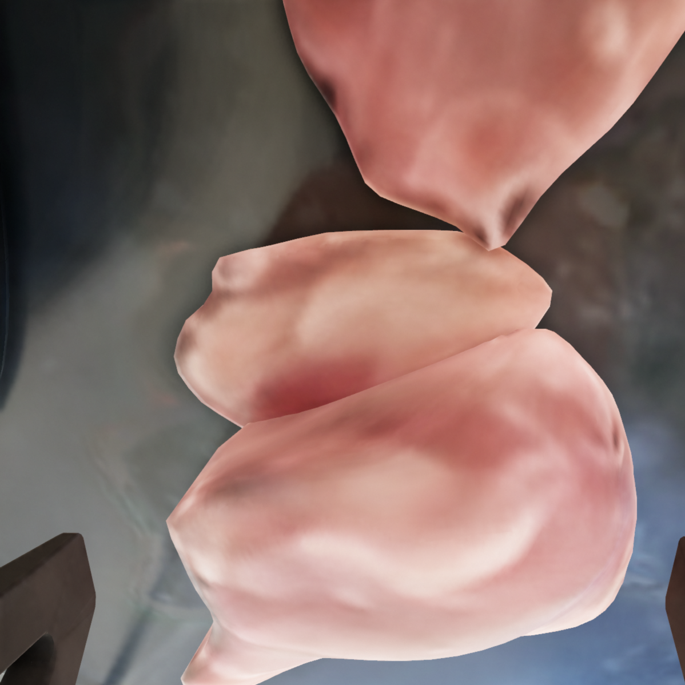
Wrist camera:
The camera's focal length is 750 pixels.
How far should the end effector advance along its axis to be level with the surface at 431,97? The surface at 431,97: 0.3 inches.
To center the surface at 371,186 on the gripper's axis, what sideways and vertical motion is required? Go 0.1 inches to the left and 2.1 inches up.
You're looking through the wrist camera. How would you move to aim straight at the surface at 354,31? Slide 0.1 inches to the left and 2.9 inches up.
After going 1.5 inches forward, am I still short of the surface at 371,186? No
Determine the left-right offset of the surface at 431,97 from the fingertips. 0.2 inches to the right, roughly.
